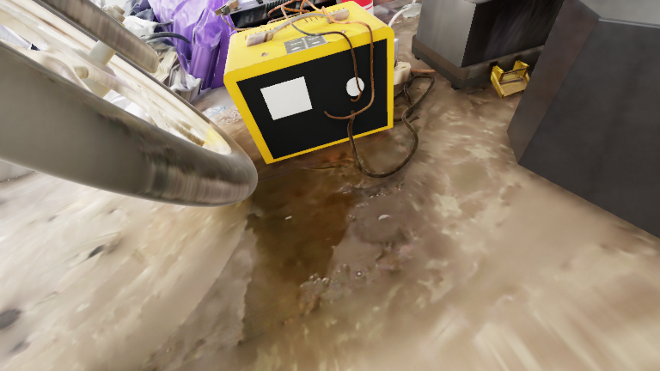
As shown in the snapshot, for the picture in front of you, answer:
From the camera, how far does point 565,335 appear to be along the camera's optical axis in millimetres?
282

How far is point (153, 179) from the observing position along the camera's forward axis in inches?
8.63

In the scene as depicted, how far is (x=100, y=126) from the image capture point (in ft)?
0.608

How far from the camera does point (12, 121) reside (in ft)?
0.497

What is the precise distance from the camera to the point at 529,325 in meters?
0.293

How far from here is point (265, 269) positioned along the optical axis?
0.403m

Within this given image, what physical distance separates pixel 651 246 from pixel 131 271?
0.808 metres

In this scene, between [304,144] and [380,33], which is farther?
[304,144]

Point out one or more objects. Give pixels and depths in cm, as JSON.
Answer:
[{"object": "motorcycle wheel", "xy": [46, 93], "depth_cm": 16.5}]

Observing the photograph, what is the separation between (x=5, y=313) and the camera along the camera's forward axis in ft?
1.441

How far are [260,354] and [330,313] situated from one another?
0.105 metres

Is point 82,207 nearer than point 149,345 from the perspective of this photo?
No

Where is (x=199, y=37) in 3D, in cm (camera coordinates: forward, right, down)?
(77.3, -41.3, -47.1)

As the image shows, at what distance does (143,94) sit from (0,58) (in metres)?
0.358

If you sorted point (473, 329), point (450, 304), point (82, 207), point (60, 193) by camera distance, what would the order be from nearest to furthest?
point (473, 329) → point (450, 304) → point (82, 207) → point (60, 193)

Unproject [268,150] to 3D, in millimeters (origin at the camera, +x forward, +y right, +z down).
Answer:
(533, -134, -76)

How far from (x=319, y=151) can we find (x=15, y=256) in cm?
70.0

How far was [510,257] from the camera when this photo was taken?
1.138ft
